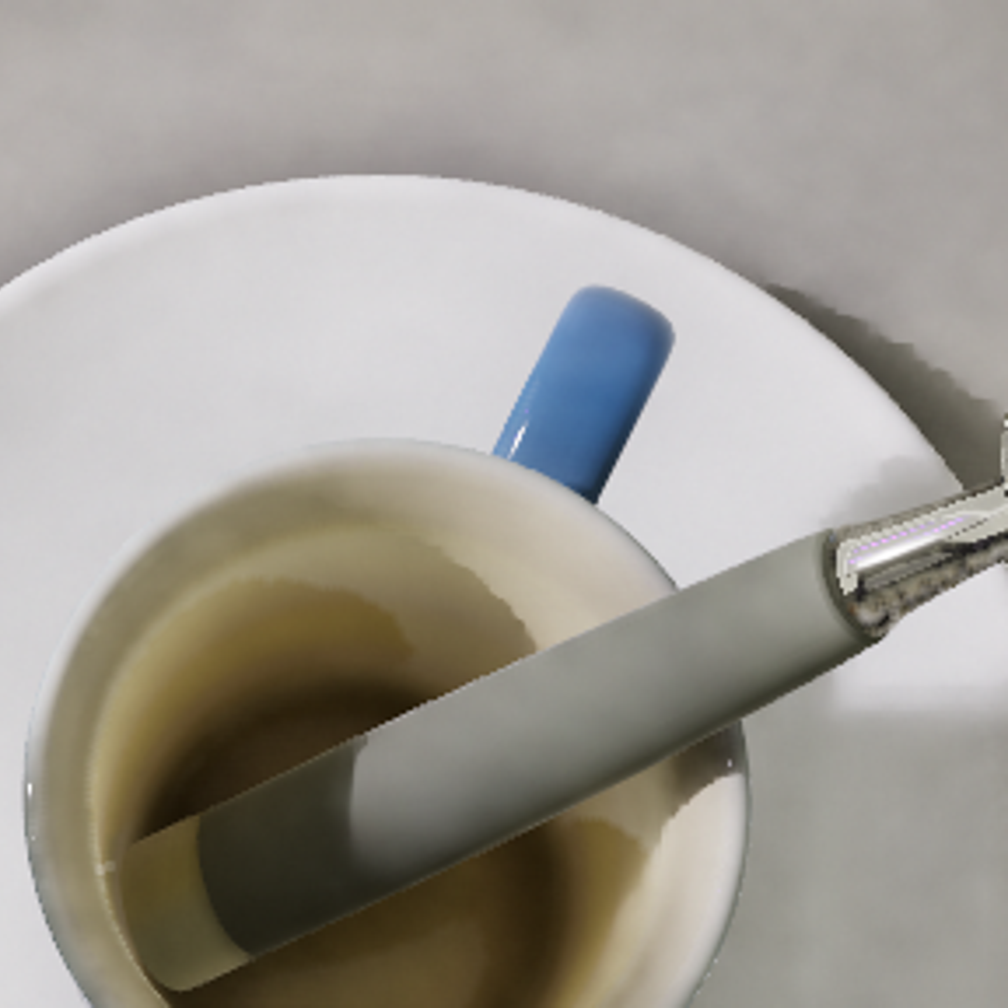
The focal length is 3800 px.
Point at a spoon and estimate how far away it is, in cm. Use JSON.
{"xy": [299, 820], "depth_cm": 35.5}
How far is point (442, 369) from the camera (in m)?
0.41
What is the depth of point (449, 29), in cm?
42.4
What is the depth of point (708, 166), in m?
0.42
